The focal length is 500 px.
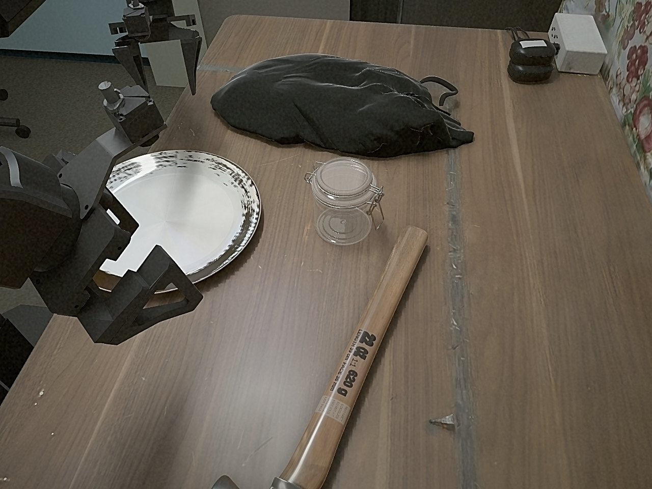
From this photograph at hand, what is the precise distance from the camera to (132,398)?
0.525 m

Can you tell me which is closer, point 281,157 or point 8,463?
point 8,463

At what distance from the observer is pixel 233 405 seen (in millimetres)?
519

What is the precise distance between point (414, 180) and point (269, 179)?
0.212 m

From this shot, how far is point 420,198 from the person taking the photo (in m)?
0.710

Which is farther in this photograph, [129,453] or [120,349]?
[120,349]

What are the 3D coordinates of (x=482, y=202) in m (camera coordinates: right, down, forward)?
(0.218, -0.058, 0.703)

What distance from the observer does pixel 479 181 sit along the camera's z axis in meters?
0.732

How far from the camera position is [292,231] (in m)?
0.673

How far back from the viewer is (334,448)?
46.7 cm

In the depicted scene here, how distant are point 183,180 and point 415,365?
0.425 meters

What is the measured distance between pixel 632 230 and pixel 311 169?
44.5 cm

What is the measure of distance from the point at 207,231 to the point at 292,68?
33.4 centimetres

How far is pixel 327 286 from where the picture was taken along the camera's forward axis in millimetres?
615

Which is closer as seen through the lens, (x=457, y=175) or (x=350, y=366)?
(x=350, y=366)

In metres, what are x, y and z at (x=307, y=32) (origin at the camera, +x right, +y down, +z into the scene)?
(-0.038, -0.429, 1.024)

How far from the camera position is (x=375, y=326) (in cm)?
54.6

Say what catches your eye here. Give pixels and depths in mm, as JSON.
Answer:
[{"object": "white power strip box", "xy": [573, 55], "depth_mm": 884}, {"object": "hammer", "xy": [346, 390], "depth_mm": 499}, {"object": "clear container", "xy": [340, 178], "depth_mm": 610}, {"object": "black adapter", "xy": [525, 48], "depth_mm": 865}]
